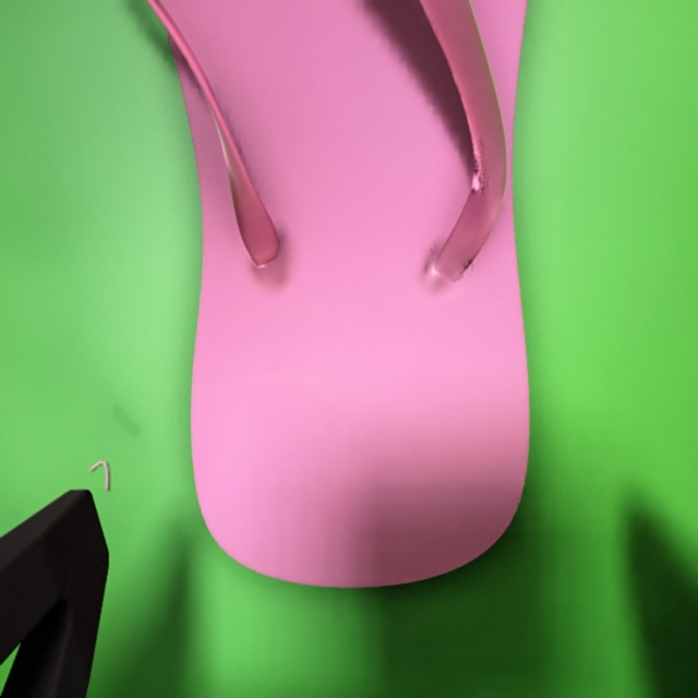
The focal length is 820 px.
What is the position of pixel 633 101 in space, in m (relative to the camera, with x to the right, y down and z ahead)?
(0.060, -0.052, 0.173)

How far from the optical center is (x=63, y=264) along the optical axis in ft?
0.593

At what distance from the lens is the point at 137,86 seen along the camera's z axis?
17.5 centimetres

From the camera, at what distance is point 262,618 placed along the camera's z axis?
19.0 centimetres

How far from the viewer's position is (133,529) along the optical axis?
18.8 centimetres

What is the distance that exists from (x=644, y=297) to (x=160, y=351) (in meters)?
0.107

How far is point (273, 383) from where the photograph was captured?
0.171 meters

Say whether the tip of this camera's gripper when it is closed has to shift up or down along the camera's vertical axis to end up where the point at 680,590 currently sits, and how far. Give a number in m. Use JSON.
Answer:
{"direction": "down", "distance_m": 0.032}

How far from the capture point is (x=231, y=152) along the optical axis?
6.00 inches

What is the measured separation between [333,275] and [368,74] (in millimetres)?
41

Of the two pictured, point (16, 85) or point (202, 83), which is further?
point (16, 85)

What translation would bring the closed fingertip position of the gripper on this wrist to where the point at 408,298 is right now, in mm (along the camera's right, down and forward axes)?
(5, -34, 54)

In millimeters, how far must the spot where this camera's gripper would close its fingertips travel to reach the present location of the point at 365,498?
58

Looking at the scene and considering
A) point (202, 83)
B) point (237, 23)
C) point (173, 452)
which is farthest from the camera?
point (173, 452)

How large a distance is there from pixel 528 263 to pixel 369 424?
0.163 feet

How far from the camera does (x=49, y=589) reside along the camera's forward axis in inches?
3.88

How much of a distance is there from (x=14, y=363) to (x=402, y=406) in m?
0.088

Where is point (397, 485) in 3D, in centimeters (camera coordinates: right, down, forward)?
(1.0, 2.9, 17.3)

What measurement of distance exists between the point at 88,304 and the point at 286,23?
74mm

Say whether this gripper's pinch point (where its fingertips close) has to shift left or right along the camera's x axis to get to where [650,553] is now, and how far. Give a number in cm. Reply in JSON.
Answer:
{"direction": "right", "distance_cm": 6.1}

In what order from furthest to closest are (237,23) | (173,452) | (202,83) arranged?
(173,452)
(237,23)
(202,83)

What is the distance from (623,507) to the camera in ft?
0.605

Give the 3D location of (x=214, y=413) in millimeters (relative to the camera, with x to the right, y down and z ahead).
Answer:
(-28, 14, 172)

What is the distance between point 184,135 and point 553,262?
8.5 centimetres

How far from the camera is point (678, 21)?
171 millimetres

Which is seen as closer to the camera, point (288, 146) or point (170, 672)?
point (288, 146)
